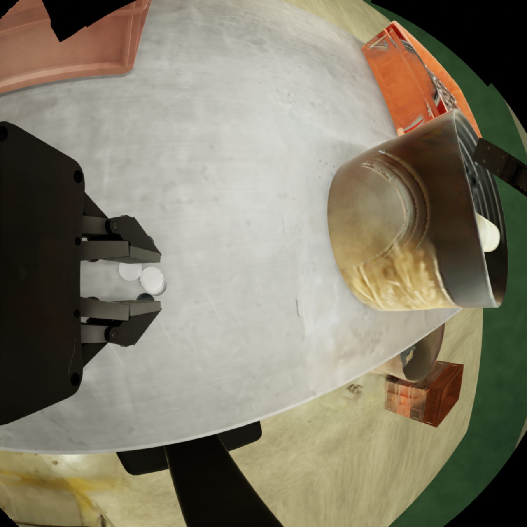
How far ahead, along the approach direction, is pixel (493,204) from the gripper fingers? (Unit: cm)
Roughly 10.4 centimetres
On which side, left or right, of the fingers is the cylindrical container near (419,208)?
Right
In the wrist view, how should the gripper be shifted to sit in line with pixel (384,297)? (Unit: cm)
20.8 centimetres right, then 1.8 centimetres down
how much to move the arm left or right and up or down so it lines up with pixel (493,204)
(Unit: cm)
40.0 centimetres right, then 10.3 centimetres up
Q: in the tool frame, how should the end effector translate to align with pixel (365,250)? (Unit: cm)
17.7 centimetres right, then 3.2 centimetres up
